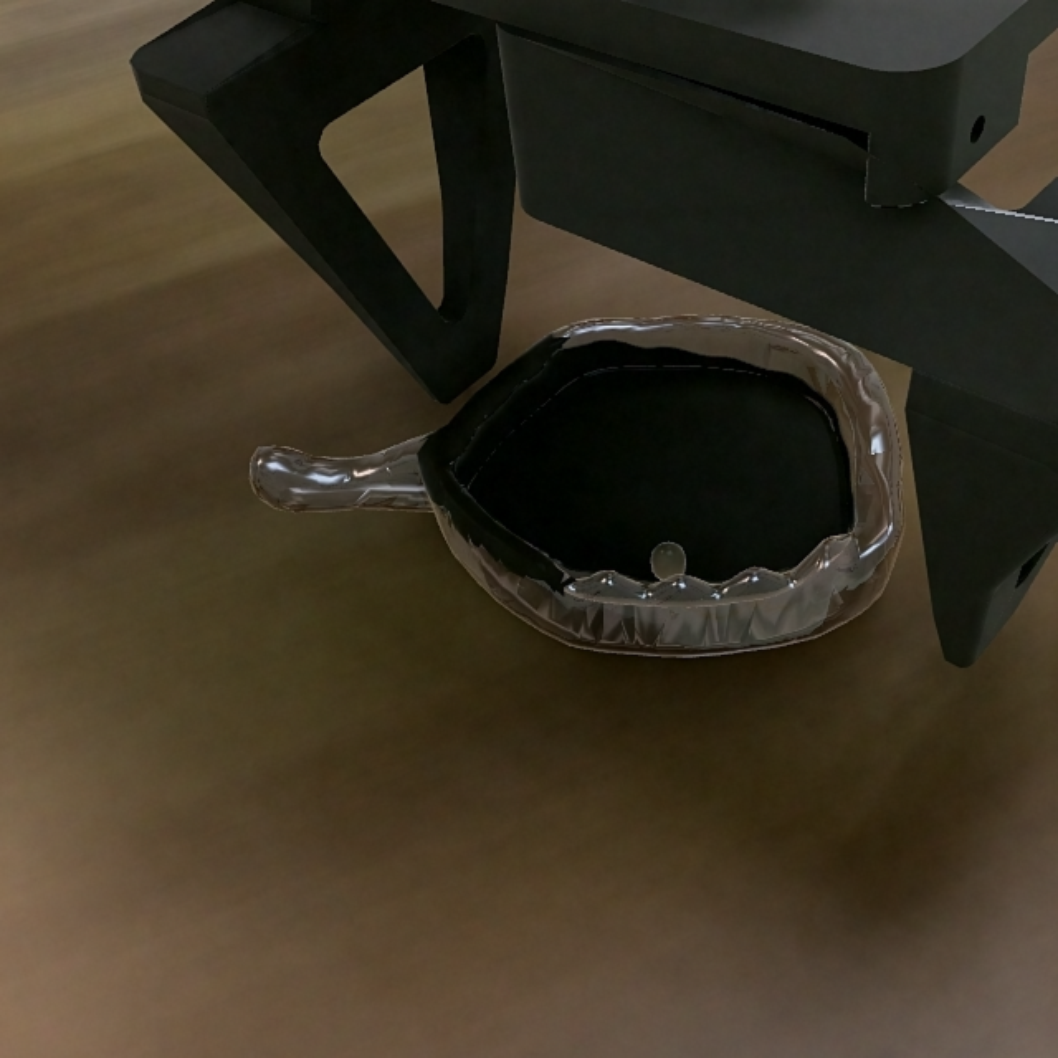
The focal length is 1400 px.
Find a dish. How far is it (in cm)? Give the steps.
Pixel: (701, 424)
Opposite edges: (263, 501), (904, 478)
Size in pixels = √((904 - 263)² + (501 - 478)²) = 641 px
True size ≈ 10.4 cm
Distance from the camera = focal length · true size / size in pixels = 1400 · 10.4 / 641 = 22.7 cm
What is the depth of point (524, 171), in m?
0.15
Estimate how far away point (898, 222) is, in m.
0.13
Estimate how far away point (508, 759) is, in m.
0.21
